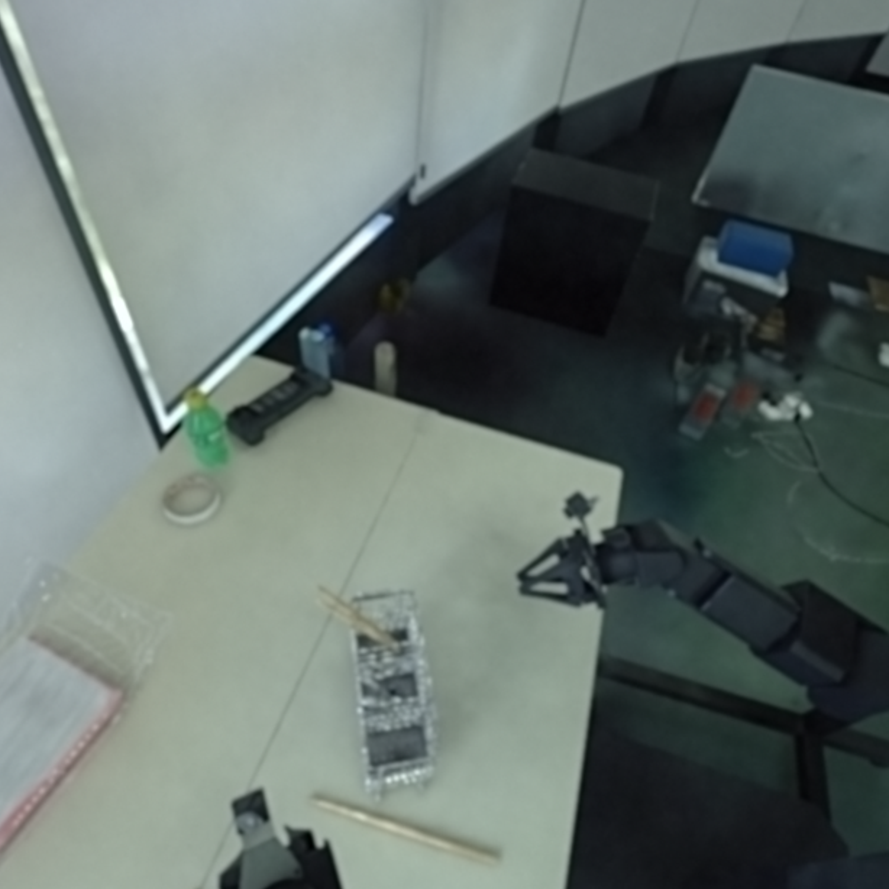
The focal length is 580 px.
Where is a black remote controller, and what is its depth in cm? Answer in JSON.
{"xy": [245, 422], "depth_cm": 103.8}
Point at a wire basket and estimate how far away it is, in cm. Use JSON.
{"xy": [385, 747], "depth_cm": 73.9}
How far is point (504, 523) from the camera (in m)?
1.01
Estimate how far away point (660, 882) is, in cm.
114.0
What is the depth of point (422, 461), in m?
1.07
